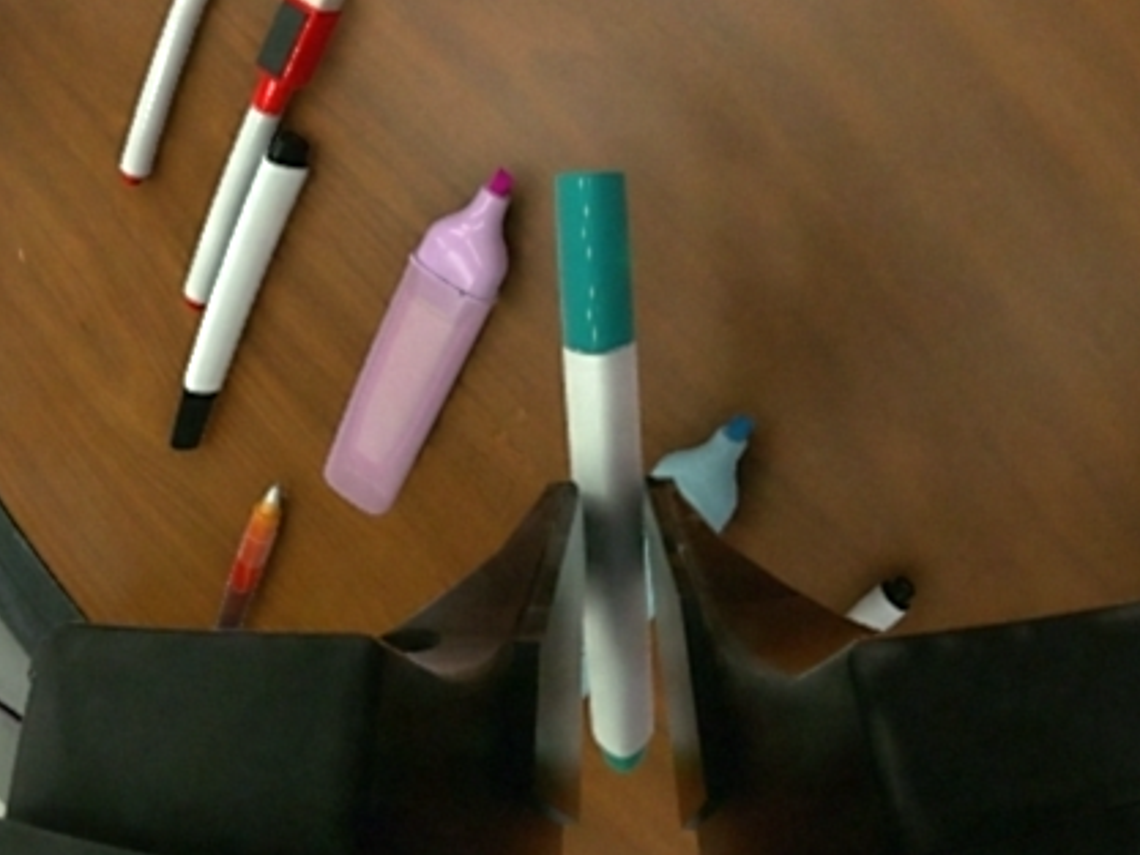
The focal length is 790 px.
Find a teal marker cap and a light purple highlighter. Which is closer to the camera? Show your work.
Teal marker cap: pixel (580, 203), depth: about 12.3 cm
Light purple highlighter: pixel (457, 285), depth: about 18.4 cm
Depths: 12.3 < 18.4
Answer: teal marker cap
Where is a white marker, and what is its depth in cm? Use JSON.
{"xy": [602, 413], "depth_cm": 13.3}
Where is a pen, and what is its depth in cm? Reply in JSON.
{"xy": [252, 550], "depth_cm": 25.0}
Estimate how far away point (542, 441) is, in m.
0.208
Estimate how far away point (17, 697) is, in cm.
42.5
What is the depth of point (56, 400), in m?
0.280
